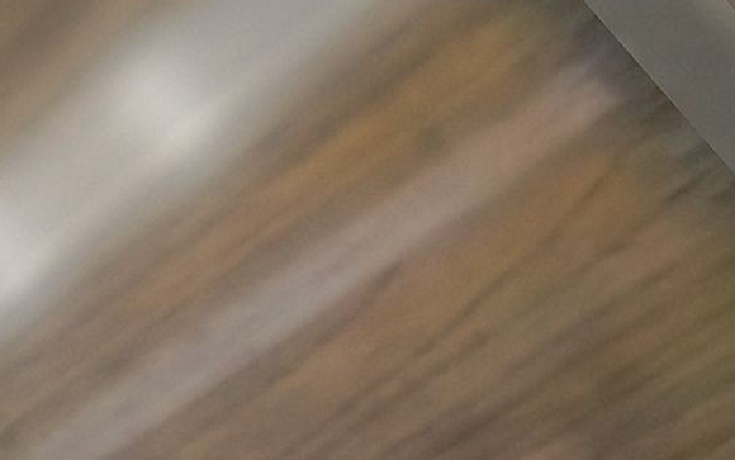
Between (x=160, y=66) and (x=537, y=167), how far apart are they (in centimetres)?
6.7

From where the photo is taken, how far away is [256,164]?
9.30 inches

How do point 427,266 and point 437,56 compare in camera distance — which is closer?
point 437,56

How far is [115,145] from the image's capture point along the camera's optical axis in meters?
0.237

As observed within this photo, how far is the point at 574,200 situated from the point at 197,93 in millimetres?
67

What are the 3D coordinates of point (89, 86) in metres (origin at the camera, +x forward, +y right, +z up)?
(0.231, -0.048, 0.025)

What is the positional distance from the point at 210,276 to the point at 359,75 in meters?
0.052

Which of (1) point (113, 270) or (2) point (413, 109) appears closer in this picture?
(2) point (413, 109)

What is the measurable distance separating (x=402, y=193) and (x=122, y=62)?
0.176 feet

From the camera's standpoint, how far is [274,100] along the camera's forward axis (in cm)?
22.9

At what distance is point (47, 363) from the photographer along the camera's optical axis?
0.267 metres

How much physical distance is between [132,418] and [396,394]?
0.182ft

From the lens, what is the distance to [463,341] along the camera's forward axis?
0.253 m

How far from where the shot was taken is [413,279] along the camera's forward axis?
24.7 centimetres

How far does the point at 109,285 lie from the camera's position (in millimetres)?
255

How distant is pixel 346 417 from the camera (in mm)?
267

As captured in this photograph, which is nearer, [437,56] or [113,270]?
[437,56]

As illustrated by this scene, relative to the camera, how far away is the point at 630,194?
0.232 m

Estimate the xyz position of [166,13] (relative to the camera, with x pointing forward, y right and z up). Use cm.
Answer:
(22.2, -3.3, 3.6)

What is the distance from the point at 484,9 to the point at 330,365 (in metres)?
0.080

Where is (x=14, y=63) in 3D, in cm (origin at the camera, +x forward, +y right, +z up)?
(23.0, -6.1, 2.9)
